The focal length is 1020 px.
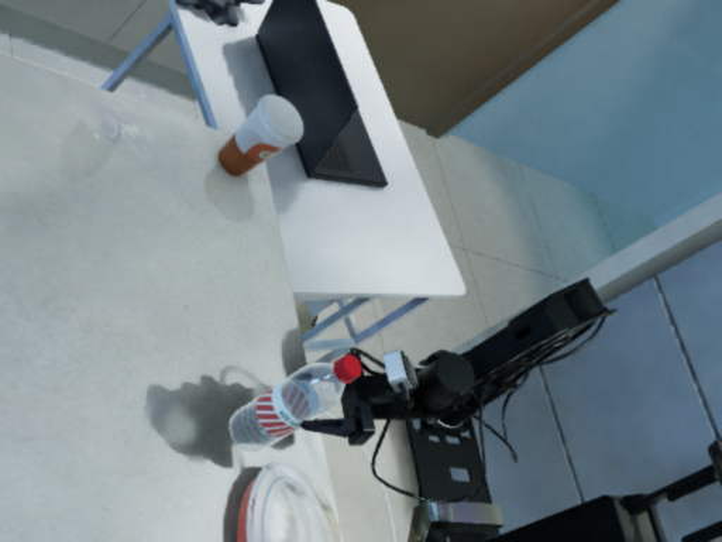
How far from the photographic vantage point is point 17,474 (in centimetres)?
121.5

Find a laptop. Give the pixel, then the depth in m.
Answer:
(291, 54), 2.059 m

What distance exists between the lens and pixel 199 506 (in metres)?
1.378

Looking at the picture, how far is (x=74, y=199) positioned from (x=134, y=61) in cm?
77.9

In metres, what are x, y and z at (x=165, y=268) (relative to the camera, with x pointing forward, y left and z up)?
(1.545, 0.296, 0.003)

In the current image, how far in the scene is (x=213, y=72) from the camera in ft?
6.650

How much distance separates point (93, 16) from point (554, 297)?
6.049 feet

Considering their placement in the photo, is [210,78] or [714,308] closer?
[210,78]

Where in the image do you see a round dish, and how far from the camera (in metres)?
[241,537], 1.371 metres

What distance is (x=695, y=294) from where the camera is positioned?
2465 mm

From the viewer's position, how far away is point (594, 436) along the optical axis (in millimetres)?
2594

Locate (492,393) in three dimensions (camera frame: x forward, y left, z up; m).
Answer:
(1.675, -0.217, -0.200)

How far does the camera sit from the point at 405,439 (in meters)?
3.088

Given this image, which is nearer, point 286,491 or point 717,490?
point 286,491

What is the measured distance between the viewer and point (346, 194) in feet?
7.029

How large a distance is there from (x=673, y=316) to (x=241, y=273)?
1.280 m

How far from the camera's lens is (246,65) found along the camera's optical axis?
2.116 metres

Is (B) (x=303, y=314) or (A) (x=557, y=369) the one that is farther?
(B) (x=303, y=314)

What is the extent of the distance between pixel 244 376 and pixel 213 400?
0.267ft

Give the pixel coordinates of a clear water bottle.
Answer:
[303,394]
